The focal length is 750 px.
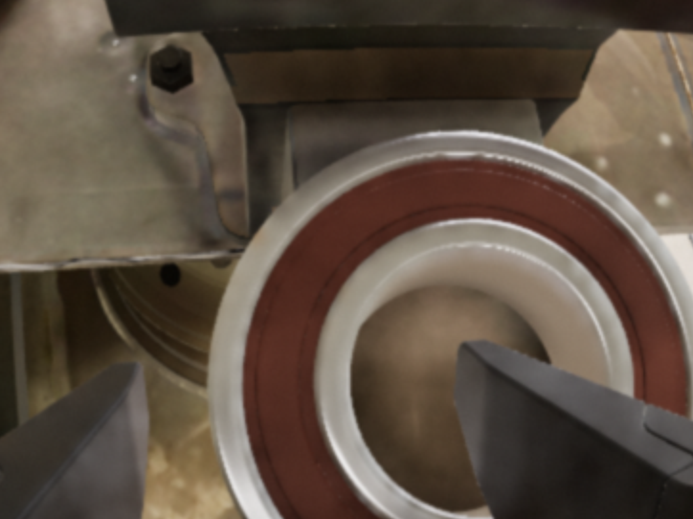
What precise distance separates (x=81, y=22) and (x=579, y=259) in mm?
249

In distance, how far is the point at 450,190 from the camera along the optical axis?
0.147 meters

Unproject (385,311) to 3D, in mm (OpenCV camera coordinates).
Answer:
(9, 11, 165)

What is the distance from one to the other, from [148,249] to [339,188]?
0.152 metres

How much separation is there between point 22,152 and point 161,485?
3.046 feet

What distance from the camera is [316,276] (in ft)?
0.455

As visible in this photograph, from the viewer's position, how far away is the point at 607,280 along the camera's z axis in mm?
146

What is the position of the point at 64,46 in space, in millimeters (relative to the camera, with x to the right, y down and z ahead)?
(-120, -93, 299)

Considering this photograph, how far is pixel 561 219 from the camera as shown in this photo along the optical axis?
14.8 centimetres

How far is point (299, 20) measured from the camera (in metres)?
0.122

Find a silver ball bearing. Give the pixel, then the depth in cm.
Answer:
[353,255], 14.1 cm

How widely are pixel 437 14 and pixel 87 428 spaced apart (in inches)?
3.48

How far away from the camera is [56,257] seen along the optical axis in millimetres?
271

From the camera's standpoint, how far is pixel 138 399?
9.7 centimetres

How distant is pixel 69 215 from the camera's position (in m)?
0.276
